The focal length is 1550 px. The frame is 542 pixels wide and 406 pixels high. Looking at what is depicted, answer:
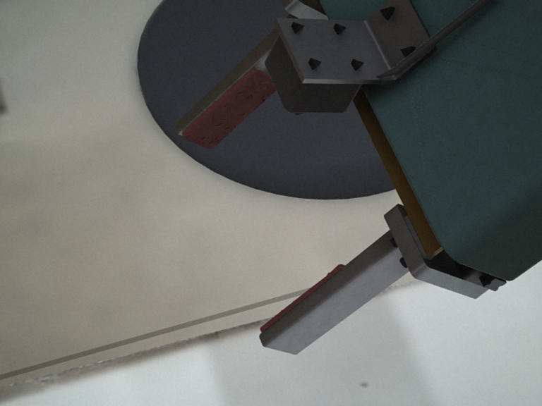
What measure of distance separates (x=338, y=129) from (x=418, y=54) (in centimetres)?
115.5

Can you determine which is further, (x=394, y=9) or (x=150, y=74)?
(x=150, y=74)

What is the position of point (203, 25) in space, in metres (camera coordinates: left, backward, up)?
(0.075, -1.730, 0.199)

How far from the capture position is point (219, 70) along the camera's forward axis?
1696 millimetres

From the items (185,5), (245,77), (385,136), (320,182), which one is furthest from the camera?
(185,5)

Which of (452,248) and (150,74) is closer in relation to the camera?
(452,248)

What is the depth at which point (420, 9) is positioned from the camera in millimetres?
505

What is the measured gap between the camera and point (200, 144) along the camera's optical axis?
59.2cm

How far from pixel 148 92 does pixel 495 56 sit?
124.6 cm

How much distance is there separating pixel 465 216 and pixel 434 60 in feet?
0.180

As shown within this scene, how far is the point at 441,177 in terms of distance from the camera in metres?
0.484

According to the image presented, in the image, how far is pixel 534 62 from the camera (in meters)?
0.470

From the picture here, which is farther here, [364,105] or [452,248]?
[364,105]

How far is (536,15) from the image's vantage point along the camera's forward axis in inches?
18.65

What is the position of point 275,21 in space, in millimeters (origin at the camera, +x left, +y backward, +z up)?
(-1, -499, 58)

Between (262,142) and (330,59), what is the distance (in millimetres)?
1154

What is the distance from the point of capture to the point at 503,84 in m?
0.476

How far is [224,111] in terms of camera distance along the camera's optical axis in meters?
0.579

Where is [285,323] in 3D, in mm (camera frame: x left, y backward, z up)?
(-5, -529, -41)

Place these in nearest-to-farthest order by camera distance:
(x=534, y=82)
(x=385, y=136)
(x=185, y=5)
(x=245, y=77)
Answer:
(x=534, y=82)
(x=385, y=136)
(x=245, y=77)
(x=185, y=5)

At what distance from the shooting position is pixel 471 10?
483 mm

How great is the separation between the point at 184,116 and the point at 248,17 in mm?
1152

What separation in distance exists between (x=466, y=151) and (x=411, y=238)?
0.033m
